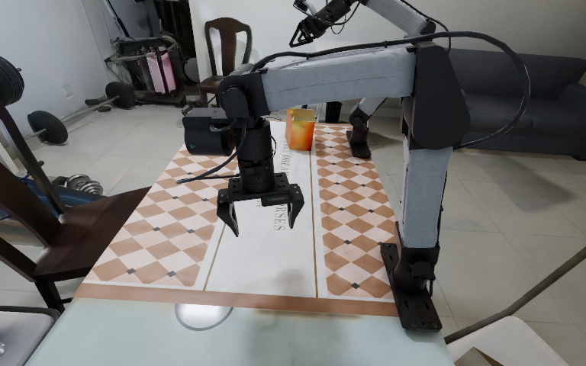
Depth reading at the orange gold box at column 301, row 128?
Answer:
Around 0.968 meters.
Could you estimate how far point column 284, row 101 is from the camera?
Answer:
The depth is 0.346 meters.
i need the depth for point column 90, row 214
Answer:
1.131 meters or so.
How far is point column 429, row 91 from me, looking through this camera?
Answer:
I'd say 0.299 meters.
